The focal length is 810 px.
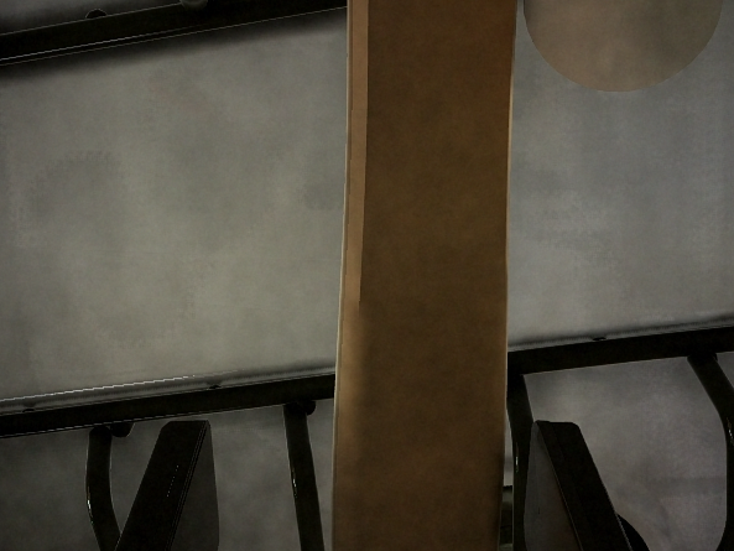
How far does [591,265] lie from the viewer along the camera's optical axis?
0.22 m

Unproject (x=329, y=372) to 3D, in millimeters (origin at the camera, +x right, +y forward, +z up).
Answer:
(-11, 246, -29)

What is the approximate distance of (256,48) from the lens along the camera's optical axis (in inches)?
7.79

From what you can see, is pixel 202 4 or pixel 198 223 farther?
pixel 198 223

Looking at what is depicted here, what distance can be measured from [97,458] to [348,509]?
15.0cm

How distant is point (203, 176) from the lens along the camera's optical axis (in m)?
0.21

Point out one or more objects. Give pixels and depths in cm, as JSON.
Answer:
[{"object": "wooden utensil", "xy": [394, 400], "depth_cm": 10.2}, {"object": "stove grate", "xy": [175, 21], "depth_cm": 19.3}]

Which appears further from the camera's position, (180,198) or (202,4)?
(180,198)

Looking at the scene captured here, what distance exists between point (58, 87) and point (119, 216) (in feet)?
0.12

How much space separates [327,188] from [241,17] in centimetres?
4.7

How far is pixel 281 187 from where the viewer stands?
8.37 inches

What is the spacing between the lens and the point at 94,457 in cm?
23.3

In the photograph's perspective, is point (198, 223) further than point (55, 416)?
No

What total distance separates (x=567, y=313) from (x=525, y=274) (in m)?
0.02

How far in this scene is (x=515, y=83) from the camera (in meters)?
0.20

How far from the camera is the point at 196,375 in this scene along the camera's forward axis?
238 mm

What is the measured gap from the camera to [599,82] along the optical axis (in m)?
0.10

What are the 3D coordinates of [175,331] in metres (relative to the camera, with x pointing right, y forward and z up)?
(-0.055, 0.232, -0.016)
